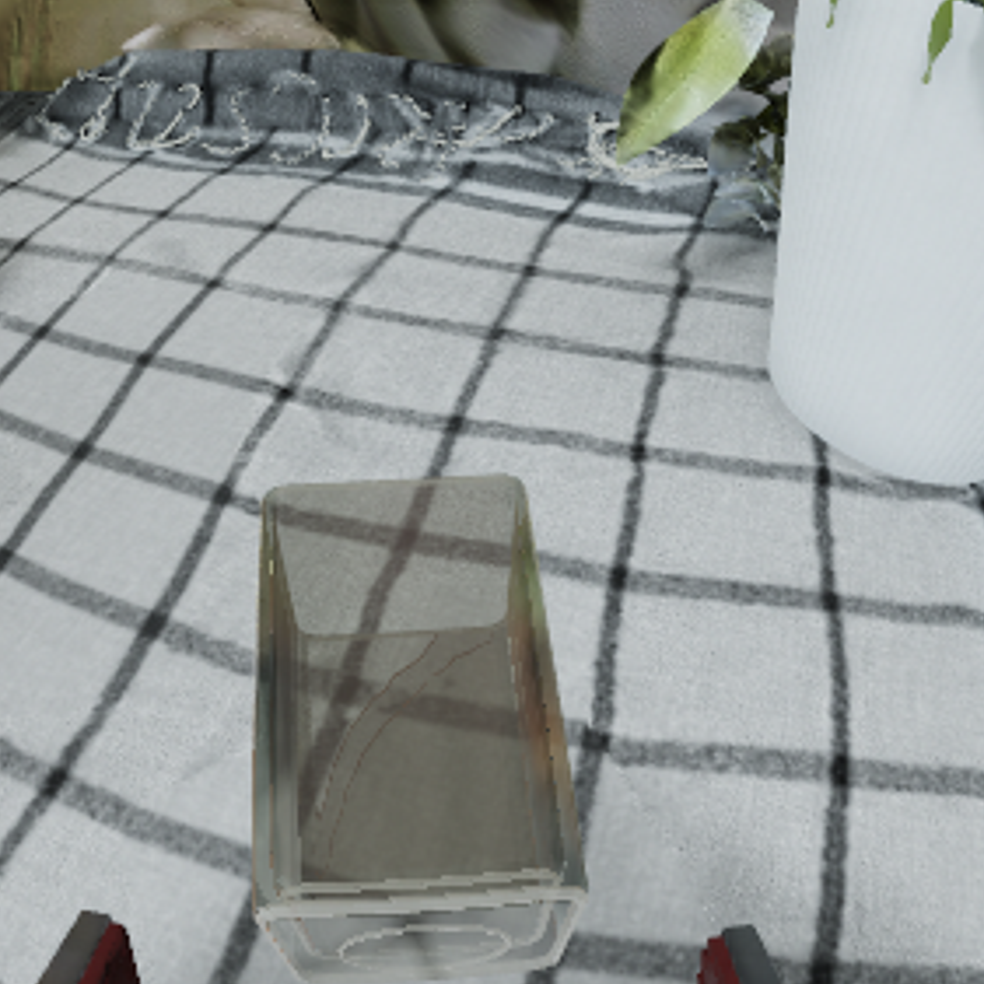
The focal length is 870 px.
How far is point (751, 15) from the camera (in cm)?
23.0
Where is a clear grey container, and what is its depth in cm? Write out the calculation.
Location: (428, 614)
Endpoints: (252, 737), (563, 722)
Size in the image = sqrt((563 - 252)**2 + (737 - 722)**2) = 311 px
Actual size ~ 5.4 cm
Distance from the camera = focal length * actual size / size in the image = 870 * 5.4 / 311 = 15.1 cm
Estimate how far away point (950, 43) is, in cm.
18.2
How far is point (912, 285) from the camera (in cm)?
22.8
